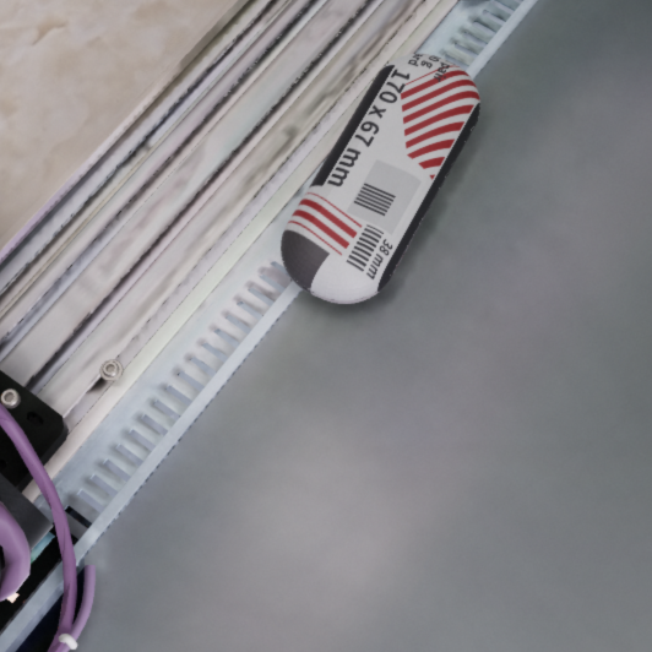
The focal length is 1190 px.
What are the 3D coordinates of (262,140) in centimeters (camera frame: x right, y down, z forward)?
(-3.9, -11.3, 72.2)

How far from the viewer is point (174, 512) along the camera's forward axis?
24.69 inches

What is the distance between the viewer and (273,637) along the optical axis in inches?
23.57

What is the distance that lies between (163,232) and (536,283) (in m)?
0.219

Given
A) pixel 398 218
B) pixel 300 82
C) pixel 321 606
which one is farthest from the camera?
pixel 300 82

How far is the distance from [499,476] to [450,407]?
4.6cm

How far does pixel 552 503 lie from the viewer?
62.1cm

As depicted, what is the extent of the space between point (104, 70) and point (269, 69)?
4.09 inches

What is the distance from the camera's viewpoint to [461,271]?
2.227 ft

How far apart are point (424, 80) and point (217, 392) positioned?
217 mm

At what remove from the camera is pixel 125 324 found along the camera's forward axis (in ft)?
2.213

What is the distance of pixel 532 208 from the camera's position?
69.4cm

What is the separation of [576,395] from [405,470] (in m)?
0.103

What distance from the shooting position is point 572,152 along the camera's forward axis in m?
0.709

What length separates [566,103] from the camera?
72.3 centimetres

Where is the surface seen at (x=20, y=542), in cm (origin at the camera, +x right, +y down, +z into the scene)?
(-7.2, 5.1, 28.0)

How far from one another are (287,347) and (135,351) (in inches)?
3.42

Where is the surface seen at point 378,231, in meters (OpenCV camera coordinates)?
(0.029, -0.052, 0.648)

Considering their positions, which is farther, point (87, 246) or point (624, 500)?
point (87, 246)

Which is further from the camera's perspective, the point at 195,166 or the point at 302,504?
the point at 195,166

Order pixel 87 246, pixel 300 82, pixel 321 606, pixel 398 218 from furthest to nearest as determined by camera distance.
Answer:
pixel 300 82 → pixel 87 246 → pixel 398 218 → pixel 321 606

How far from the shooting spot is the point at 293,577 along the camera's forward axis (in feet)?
2.003
